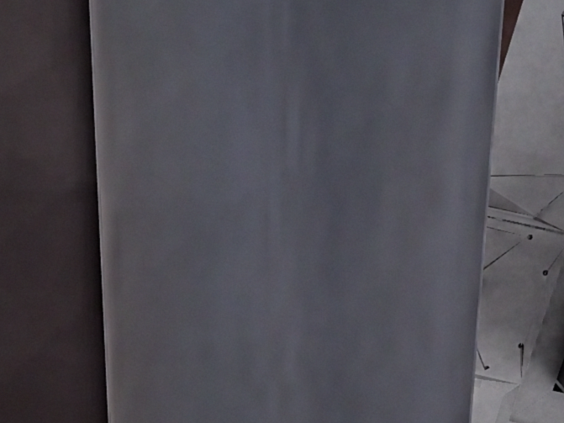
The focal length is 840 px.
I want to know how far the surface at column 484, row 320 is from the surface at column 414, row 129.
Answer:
61.0 centimetres
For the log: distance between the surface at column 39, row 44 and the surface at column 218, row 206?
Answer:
2.1 centimetres
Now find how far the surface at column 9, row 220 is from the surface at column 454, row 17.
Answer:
3.8 centimetres
